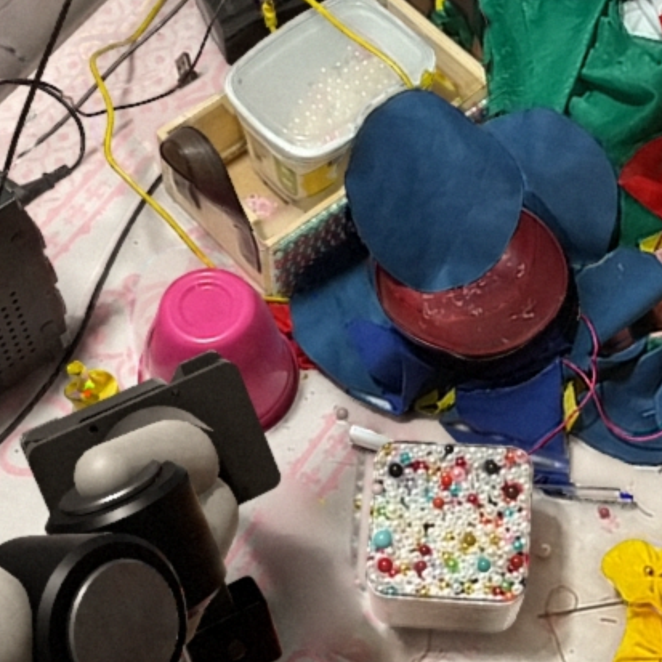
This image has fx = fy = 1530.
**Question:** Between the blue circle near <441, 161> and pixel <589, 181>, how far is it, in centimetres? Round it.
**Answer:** about 9 cm

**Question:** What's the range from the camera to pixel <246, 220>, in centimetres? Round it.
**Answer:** about 91 cm

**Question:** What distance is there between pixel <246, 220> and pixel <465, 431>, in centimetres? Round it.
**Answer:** about 18 cm

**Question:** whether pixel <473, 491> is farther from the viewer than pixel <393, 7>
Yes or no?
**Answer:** no

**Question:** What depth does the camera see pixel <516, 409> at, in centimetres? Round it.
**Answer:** about 90 cm

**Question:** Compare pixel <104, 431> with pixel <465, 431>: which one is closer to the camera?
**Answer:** pixel <104, 431>

